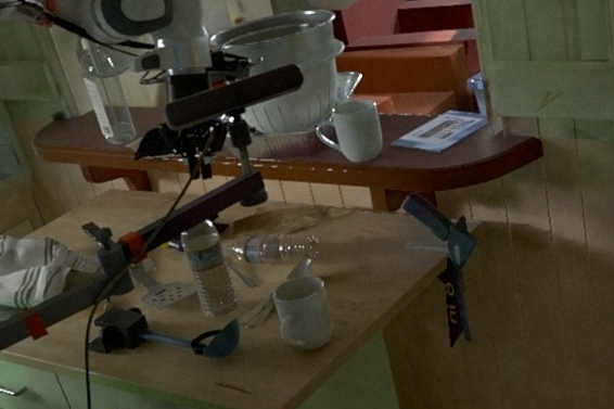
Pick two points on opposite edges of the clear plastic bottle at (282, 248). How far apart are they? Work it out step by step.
Real size ≈ 19.2 cm
Opposite edges: (226, 248), (320, 248)
Size in pixels = 320 − 226 = 94 px
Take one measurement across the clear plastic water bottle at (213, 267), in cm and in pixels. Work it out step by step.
Real size ≈ 6.2 cm
Opposite edges: (192, 275), (226, 264)
Size in pixels = √((226 − 192)² + (275 − 264)²) = 36 px
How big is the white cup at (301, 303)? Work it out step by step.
Real size ≈ 12.1 cm
Opposite edges: (296, 277), (311, 349)
Size in pixels = √((311 − 296)² + (349 − 277)²) = 74 px
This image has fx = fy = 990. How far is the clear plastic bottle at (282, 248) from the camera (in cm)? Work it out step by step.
Distance from the camera = focal length × real size / size in pixels = 990 × 19.2 / 94 = 202.2 cm
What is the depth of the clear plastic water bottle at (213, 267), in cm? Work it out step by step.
Distance from the camera = focal length × real size / size in pixels = 990 × 6.2 / 36 = 170.5 cm
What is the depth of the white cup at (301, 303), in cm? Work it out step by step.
Distance from the camera = focal length × real size / size in pixels = 990 × 12.1 / 74 = 161.9 cm
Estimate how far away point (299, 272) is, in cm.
182.1
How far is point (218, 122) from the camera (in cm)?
161.3
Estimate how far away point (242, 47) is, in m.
1.851
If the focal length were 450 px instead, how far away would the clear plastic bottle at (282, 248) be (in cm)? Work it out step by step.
Distance from the camera = focal length × real size / size in pixels = 450 × 19.2 / 94 = 91.9 cm
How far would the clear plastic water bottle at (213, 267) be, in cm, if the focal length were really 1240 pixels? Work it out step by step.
Distance from the camera = focal length × real size / size in pixels = 1240 × 6.2 / 36 = 213.6 cm
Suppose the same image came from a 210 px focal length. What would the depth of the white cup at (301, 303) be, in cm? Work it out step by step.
Distance from the camera = focal length × real size / size in pixels = 210 × 12.1 / 74 = 34.3 cm
